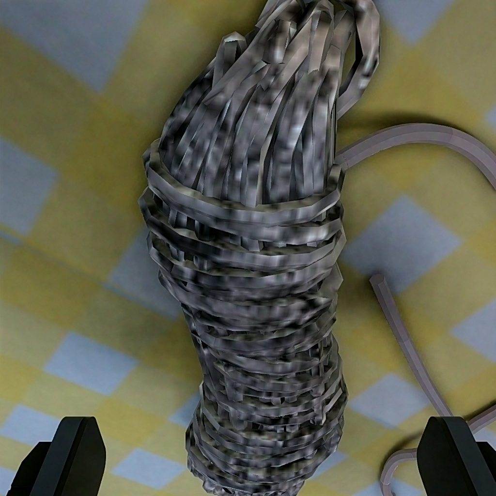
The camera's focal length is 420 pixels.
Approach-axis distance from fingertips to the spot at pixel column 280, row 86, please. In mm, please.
13 millimeters
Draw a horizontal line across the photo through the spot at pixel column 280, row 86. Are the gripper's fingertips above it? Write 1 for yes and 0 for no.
0
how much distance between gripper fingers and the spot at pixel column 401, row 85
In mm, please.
94 millimeters
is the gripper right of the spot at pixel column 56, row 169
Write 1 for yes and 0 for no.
1
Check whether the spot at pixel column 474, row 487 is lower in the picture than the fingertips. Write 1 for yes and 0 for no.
1
